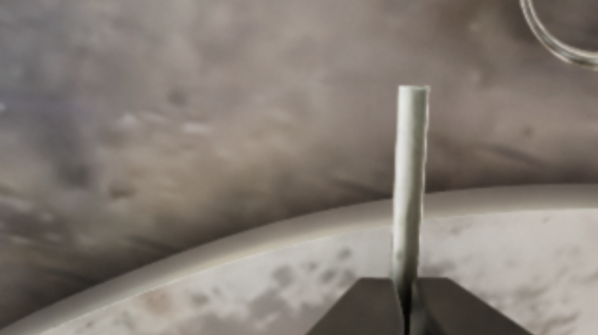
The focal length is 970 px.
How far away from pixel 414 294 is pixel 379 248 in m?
0.028

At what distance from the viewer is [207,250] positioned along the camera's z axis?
0.459ft

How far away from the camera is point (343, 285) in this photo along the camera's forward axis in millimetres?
134

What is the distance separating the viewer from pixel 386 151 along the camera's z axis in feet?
0.451

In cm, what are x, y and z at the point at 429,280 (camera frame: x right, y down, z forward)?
(1.4, 1.2, 10.4)

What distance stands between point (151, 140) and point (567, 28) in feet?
0.194

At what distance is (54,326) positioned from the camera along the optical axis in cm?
13.8

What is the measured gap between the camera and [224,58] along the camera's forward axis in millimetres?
133

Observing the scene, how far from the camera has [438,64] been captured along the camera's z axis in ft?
0.435

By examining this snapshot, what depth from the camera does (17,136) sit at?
0.138 metres

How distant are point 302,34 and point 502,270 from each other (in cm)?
4.2

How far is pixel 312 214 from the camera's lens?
140 millimetres

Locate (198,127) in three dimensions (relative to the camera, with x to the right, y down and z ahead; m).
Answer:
(-0.014, -0.006, 0.137)

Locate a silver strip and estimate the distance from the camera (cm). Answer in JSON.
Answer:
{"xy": [408, 235], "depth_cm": 10.4}
